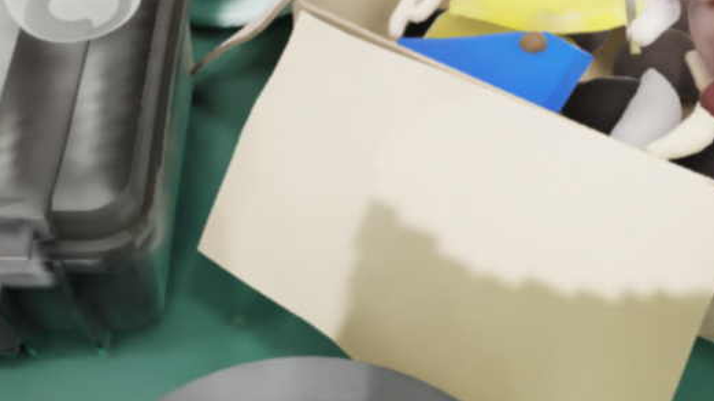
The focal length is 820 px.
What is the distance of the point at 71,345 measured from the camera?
0.413 meters

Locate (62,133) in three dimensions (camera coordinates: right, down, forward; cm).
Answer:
(-12.3, -2.8, 33.6)

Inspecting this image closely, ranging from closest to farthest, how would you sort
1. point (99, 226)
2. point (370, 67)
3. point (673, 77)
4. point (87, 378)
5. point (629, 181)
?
point (99, 226) → point (629, 181) → point (370, 67) → point (87, 378) → point (673, 77)

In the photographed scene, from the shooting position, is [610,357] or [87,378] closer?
[610,357]

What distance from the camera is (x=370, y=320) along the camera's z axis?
358 mm

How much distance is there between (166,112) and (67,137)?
0.164ft

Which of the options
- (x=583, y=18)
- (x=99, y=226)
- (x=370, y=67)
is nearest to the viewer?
(x=99, y=226)

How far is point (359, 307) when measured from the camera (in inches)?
14.16

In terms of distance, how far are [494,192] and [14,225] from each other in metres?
0.195

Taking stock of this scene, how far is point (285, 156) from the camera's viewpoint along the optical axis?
380 millimetres

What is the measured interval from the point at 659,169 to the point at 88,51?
25.1 centimetres

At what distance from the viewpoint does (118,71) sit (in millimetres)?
361

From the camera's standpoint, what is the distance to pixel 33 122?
0.339 meters

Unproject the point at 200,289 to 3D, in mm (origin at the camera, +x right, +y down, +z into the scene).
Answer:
(-84, 48, 436)

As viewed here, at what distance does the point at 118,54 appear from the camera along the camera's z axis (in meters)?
0.368

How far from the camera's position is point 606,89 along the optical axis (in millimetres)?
471

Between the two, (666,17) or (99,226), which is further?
(666,17)

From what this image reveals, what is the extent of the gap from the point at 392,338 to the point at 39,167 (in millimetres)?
164

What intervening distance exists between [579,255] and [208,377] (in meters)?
0.187

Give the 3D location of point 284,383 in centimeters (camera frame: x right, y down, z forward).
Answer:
(-1.8, 4.7, 20.6)

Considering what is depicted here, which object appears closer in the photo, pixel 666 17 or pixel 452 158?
pixel 452 158

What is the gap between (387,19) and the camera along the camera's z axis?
1.715ft

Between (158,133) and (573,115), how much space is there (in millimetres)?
245
